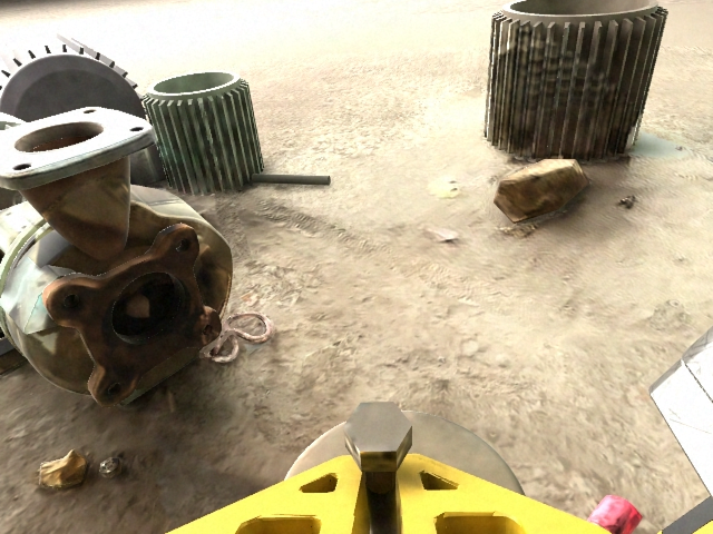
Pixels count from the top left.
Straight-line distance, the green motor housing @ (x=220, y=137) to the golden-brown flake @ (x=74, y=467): 73 centimetres.
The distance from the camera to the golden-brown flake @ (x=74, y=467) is 55 centimetres.
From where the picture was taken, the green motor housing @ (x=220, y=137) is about 108 centimetres away.
